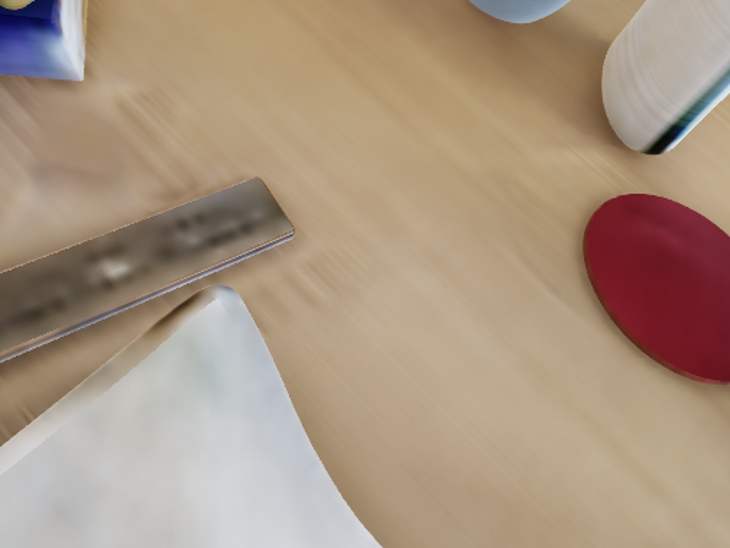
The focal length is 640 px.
Checking: how far is the point at (312, 528) from my camera right now? Tell me briefly.
Roughly 12 centimetres from the viewpoint.
Which is at less depth: the point at (655, 93) or the point at (130, 461)? Tell me briefly.
Closer: the point at (130, 461)
distance camera the red round coaster at pixel (727, 323)
Tell me briefly.
About 25 centimetres.
Which is closer to the camera if you compare the point at (68, 15) and the point at (636, 61)? Tell me briefly.
The point at (68, 15), it seems.
distance camera the point at (590, 217)
Answer in a sentence.
It's about 26 centimetres away.
Kindly provide the distance between the point at (609, 242) and the red round coaster at pixel (727, 323). Tell me briefly.
Best guess: 5 centimetres.
